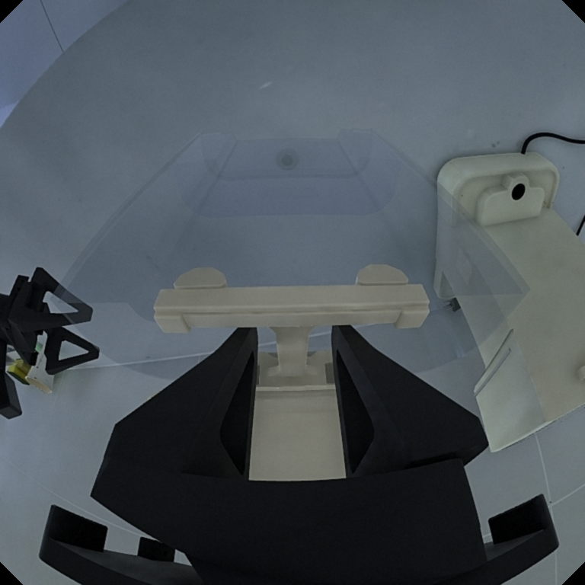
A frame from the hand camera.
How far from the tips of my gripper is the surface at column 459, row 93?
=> Distance is 11.8 inches.
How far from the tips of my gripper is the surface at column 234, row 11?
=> Distance is 10.7 inches.
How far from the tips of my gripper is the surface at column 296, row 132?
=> Distance is 8.7 inches.
